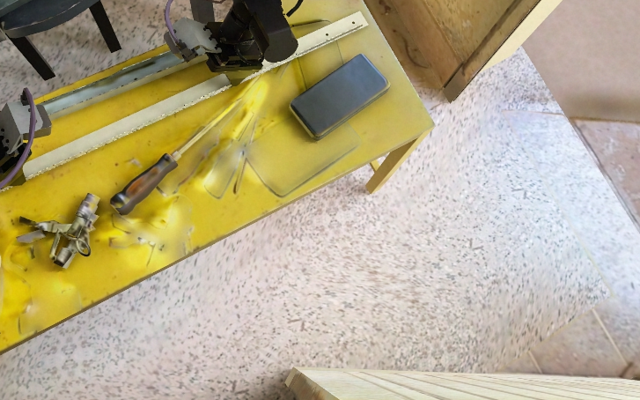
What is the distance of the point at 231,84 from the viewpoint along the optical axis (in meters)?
1.12

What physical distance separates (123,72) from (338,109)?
0.38 m

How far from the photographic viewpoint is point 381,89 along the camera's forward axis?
44.92 inches

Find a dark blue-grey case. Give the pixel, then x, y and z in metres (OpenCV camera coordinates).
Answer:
(334,100), at (0.026, -0.180, 1.127)

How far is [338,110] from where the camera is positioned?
3.686ft

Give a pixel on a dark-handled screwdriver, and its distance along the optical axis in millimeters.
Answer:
[136, 188], 1051 millimeters

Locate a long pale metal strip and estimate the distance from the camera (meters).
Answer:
[158,110], 1.113 meters

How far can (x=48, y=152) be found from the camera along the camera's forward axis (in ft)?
3.54

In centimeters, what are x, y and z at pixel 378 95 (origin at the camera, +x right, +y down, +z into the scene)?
(10.8, -19.2, 114.3)

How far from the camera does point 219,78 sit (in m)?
1.14

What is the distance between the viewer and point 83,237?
104.3 centimetres

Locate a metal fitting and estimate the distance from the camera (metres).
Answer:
[84, 225], 1.046 metres

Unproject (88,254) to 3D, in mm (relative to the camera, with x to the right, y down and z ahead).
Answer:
(-365, 85, 1022)

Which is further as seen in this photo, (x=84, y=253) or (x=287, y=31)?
(x=84, y=253)

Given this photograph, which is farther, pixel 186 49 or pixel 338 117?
pixel 338 117

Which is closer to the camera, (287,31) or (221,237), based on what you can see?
(287,31)

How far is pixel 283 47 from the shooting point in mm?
944

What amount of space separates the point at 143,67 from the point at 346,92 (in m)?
0.36

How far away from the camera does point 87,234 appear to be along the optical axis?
3.426ft

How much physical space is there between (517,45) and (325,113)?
0.86 meters

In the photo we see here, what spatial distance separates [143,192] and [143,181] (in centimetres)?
1.7
